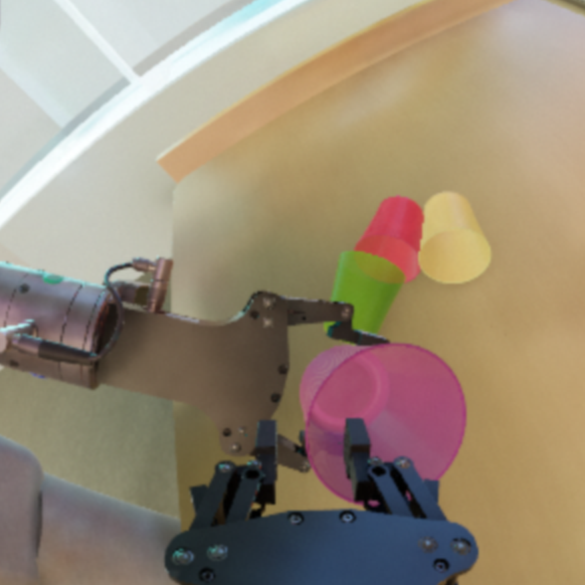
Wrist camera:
Question: closest to cam between the spot at pixel (244, 234) and the yellow plastic cup near (445, 256)? Answer in a sentence.
Answer: Measured from the camera, the closer of the spot at pixel (244, 234) and the yellow plastic cup near (445, 256) is the yellow plastic cup near (445, 256).

Question: How far does the spot at pixel (55, 503) lie from the point of view of this shot? Answer in a sentence.
Answer: From where the picture was taken, the spot at pixel (55, 503) is about 386 millimeters away.

Question: camera to the spot at pixel (330, 185) distance pls
Answer in a sentence.
Answer: The spot at pixel (330, 185) sits 661 millimeters from the camera.

Question: Is it the case that the spot at pixel (491, 83) is closer to the camera than the spot at pixel (443, 521)? True or false?
Answer: false

Question: Is the spot at pixel (288, 73) in excess of 2000 millimeters from the lens? True or false?
Answer: false

Question: Please give distance of the yellow plastic cup near (445, 256) from the spot at pixel (443, 521). Answer in a sentence.
Answer: The vector from the yellow plastic cup near (445, 256) to the spot at pixel (443, 521) has a length of 396 millimeters.

Question: what depth is the spot at pixel (218, 268) at
Answer in a sentence.
Answer: The z-distance from the camera to the spot at pixel (218, 268) is 684 millimeters.

